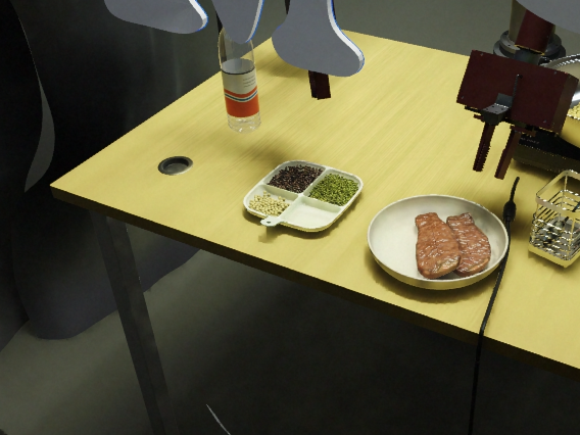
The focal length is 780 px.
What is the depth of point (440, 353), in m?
2.025
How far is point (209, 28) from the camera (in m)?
2.066
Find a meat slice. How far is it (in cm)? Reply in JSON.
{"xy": [436, 252], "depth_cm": 115.2}
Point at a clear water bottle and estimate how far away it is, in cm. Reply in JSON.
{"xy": [232, 54], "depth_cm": 136.0}
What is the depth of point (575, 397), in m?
1.913
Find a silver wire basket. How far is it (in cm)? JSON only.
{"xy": [574, 245], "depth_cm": 119.2}
